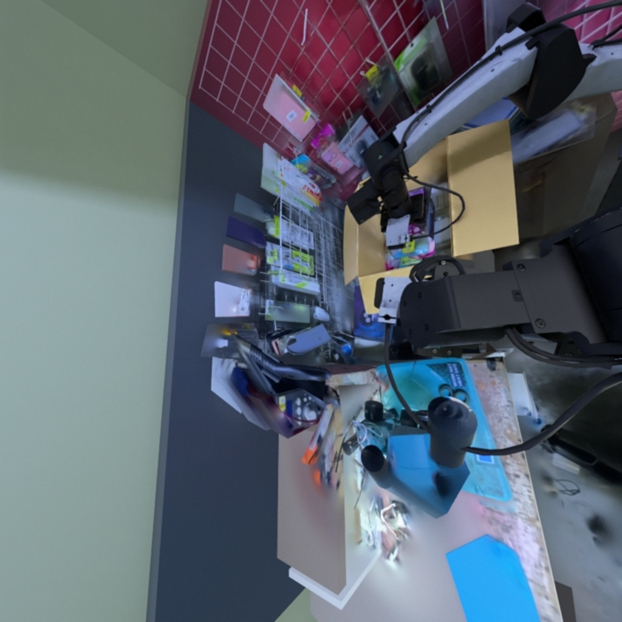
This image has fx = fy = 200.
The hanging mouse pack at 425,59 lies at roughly 618 mm from the camera.
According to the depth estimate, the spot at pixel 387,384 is 660 mm from the camera.
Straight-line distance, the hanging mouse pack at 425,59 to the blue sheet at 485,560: 1367 mm.
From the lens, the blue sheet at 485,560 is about 463 mm away.
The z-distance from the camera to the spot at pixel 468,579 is 481 mm.
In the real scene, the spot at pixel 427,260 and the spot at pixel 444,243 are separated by 511 mm, point to point.
